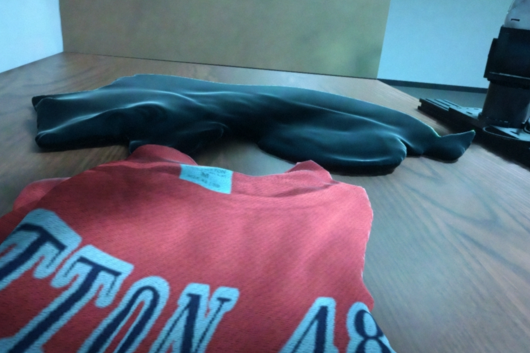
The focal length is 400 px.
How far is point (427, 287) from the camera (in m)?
0.255
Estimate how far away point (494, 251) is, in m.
0.308
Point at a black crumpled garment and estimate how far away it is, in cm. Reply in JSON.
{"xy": [160, 108], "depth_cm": 45.0}
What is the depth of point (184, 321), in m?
0.145
